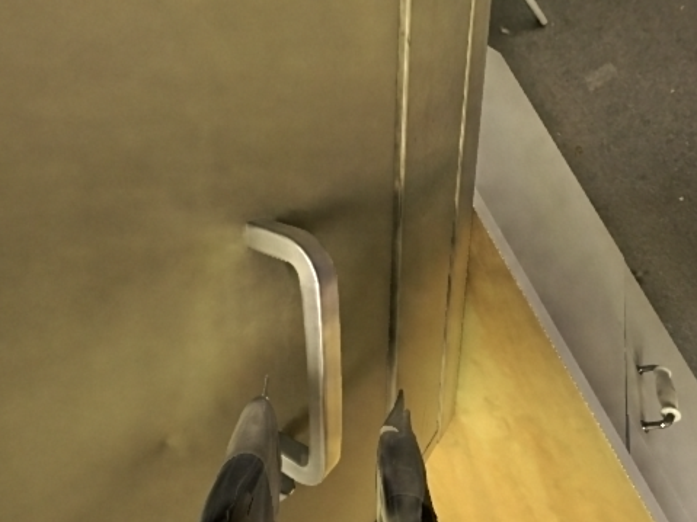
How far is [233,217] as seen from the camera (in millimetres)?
114

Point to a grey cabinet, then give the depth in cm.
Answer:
[652, 361], 63.5 cm

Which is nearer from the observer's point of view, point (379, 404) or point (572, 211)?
point (379, 404)

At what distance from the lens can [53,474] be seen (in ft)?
0.293

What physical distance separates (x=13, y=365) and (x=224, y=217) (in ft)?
0.186

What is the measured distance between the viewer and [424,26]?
0.582ft

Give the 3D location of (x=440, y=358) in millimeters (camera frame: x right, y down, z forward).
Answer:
(74, 76, 303)

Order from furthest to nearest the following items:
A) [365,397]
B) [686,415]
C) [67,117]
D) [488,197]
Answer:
[686,415] > [488,197] > [365,397] > [67,117]

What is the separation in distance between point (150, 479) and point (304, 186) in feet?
0.331

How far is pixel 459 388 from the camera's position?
1.169 feet

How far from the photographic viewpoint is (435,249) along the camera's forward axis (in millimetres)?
249

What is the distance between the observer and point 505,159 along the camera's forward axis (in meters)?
0.518

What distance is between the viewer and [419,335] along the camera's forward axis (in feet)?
0.835

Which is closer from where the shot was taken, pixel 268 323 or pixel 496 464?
pixel 268 323

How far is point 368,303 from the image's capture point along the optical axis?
0.637ft

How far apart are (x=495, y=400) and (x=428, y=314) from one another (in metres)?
0.137

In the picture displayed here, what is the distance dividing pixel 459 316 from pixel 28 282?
0.294 meters

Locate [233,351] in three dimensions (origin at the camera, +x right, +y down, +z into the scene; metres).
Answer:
(-0.037, 0.029, 0.125)
